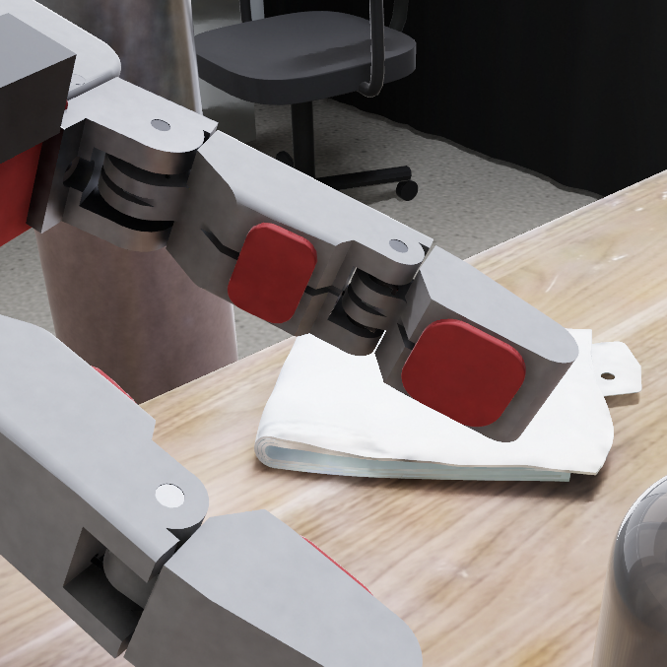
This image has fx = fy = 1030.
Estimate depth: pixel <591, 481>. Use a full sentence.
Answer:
Pixel <591, 481> is at a depth of 0.454 m.
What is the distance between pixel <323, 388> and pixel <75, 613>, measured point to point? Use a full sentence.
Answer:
Between pixel <323, 388> and pixel <75, 613>, the distance is 0.285 m.
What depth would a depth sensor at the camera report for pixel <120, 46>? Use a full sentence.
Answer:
Looking through the camera, pixel <120, 46> is about 0.714 m away.
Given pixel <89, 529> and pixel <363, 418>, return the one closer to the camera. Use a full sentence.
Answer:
Of pixel <89, 529> and pixel <363, 418>, the lower depth value goes to pixel <89, 529>.
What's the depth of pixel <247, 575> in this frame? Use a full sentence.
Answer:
The distance from the camera to pixel <247, 575> is 0.196 m.
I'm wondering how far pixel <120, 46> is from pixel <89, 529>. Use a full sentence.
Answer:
As the crow flies, pixel <89, 529> to pixel <120, 46> is 0.578 m.
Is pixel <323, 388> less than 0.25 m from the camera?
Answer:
No
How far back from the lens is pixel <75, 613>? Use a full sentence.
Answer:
From the lens, pixel <75, 613> is about 0.212 m away.
